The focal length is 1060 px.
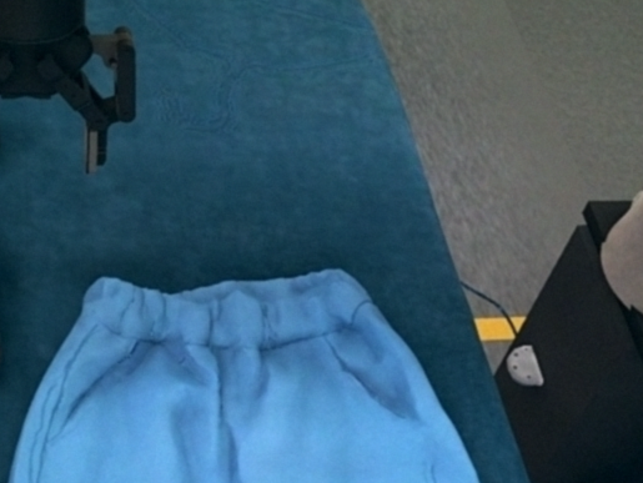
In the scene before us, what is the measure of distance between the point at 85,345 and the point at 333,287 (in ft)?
0.619

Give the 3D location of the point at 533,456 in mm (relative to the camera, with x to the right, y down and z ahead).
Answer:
(219, 222, 1088)

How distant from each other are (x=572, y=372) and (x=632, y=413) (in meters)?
0.070

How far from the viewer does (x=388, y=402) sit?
797 mm

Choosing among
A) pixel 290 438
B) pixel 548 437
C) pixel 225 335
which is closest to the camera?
pixel 290 438

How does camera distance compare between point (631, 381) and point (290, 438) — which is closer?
point (290, 438)

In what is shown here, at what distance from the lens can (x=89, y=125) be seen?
721 millimetres

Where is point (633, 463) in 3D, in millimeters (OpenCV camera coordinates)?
(325, 231, 1095)

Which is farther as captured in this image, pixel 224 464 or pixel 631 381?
pixel 631 381

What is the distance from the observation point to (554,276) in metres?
1.035

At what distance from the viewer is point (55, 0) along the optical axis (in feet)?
2.067

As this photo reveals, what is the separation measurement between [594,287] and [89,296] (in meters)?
0.451

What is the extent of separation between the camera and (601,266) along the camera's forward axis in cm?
96.0

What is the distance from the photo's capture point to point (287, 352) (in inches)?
31.80

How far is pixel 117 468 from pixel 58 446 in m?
0.043

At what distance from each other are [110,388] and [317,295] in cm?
17.0

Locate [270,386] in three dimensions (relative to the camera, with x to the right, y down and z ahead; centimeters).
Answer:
(-3.7, 10.5, 76.9)

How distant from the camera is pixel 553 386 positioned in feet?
3.414

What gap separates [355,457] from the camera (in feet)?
2.508

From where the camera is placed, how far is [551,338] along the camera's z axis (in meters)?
1.045

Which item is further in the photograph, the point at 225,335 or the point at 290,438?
the point at 225,335

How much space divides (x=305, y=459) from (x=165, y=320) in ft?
0.496

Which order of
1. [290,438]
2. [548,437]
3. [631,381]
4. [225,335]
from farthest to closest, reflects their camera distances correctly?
[548,437]
[631,381]
[225,335]
[290,438]
